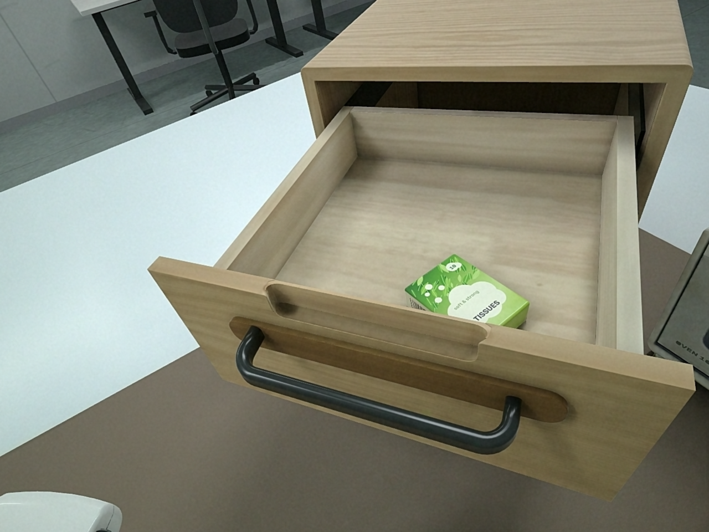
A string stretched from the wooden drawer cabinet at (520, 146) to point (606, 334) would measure 23 cm.
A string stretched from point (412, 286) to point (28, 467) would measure 54 cm.
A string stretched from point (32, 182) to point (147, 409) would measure 85 cm.
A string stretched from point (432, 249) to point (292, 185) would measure 14 cm.
